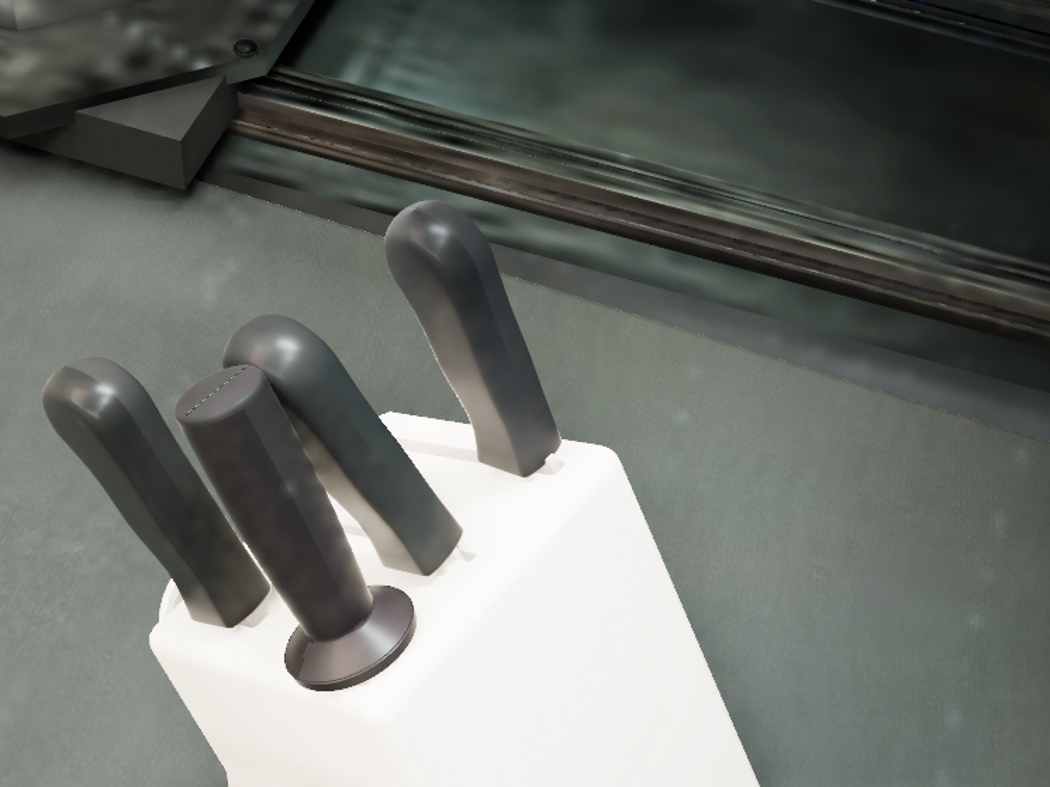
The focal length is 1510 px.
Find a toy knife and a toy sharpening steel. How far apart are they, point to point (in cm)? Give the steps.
Toy knife: pixel (107, 424), depth ≈ 25.0 cm
Toy sharpening steel: pixel (245, 428), depth ≈ 22.6 cm
Difference in the image plane ≈ 2.8 cm
Depth difference = 25.0 − 22.6 = 2.4 cm
Total distance = √(difference in the image plane² + depth difference²) = √(2.8² + 2.4²) = 3.7 cm
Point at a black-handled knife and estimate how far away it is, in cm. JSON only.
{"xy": [479, 358], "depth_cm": 26.3}
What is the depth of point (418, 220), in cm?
25.4
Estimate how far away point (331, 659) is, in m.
0.246
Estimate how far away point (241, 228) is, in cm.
49.1
